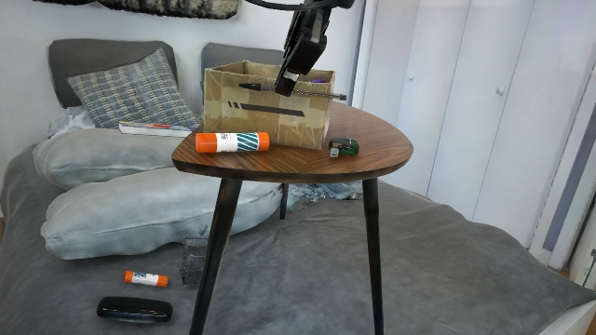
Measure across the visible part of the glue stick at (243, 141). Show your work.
True size ≈ 7.7 cm
Edge pixels: (217, 142), (269, 141)
Apparent size = √((269 - 217)² + (142 - 141)²) = 52 px
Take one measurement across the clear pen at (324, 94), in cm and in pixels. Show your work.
True size ≈ 7.3 cm
Edge pixels: (292, 91), (346, 97)
Apparent size = √((346 - 292)² + (97 - 91)²) = 54 px
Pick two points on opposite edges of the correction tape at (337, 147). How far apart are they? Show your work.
True size ≈ 4.8 cm
Edge pixels: (328, 147), (359, 147)
Apparent size = 359 - 328 = 31 px
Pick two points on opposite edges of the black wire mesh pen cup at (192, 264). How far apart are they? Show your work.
True size ≈ 13.2 cm
Edge pixels: (190, 286), (196, 237)
Apparent size = √((196 - 190)² + (286 - 237)²) = 49 px
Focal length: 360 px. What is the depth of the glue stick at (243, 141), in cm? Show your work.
Depth = focal length · true size / apparent size = 360 · 7.7 / 52 = 53.3 cm
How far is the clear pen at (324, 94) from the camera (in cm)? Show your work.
Depth = focal length · true size / apparent size = 360 · 7.3 / 54 = 48.7 cm
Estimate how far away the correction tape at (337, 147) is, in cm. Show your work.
Depth = focal length · true size / apparent size = 360 · 4.8 / 31 = 55.7 cm
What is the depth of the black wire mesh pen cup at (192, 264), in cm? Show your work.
Depth = focal length · true size / apparent size = 360 · 13.2 / 49 = 97.0 cm
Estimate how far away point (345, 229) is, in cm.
127.2
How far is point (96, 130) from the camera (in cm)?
119.7
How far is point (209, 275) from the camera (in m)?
0.608
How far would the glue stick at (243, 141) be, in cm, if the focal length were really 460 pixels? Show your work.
Depth = focal length · true size / apparent size = 460 · 7.7 / 52 = 68.1 cm
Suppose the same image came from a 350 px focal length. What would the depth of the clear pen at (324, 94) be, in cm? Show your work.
Depth = focal length · true size / apparent size = 350 · 7.3 / 54 = 47.3 cm
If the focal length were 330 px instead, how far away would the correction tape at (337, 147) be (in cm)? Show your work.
Depth = focal length · true size / apparent size = 330 · 4.8 / 31 = 51.1 cm
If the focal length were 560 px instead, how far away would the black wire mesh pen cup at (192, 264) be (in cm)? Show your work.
Depth = focal length · true size / apparent size = 560 · 13.2 / 49 = 150.9 cm
